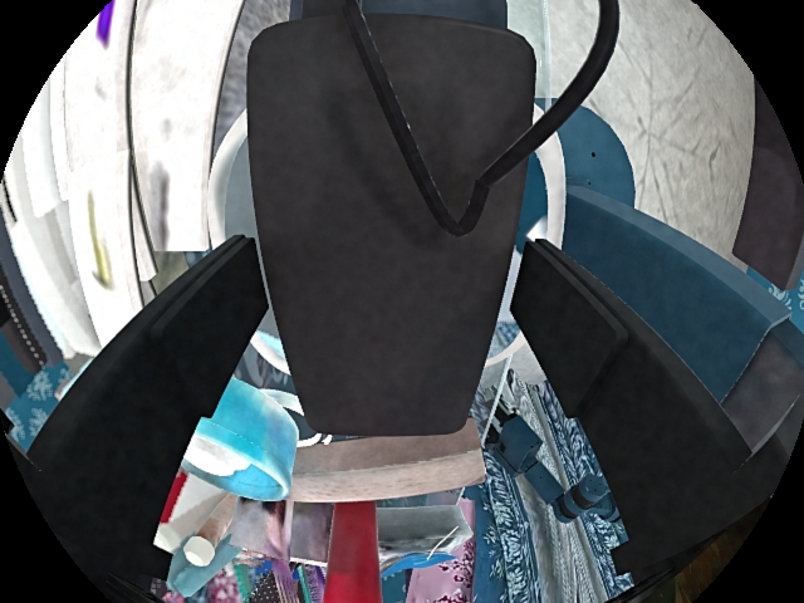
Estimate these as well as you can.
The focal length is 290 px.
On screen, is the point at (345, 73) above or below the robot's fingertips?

above

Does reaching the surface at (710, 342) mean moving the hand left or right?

right

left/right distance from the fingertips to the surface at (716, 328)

right 0.33 metres

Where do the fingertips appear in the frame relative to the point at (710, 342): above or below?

above

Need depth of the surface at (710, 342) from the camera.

0.18 metres

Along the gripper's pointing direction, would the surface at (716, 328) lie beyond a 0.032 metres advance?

yes

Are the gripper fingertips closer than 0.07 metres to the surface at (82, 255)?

no

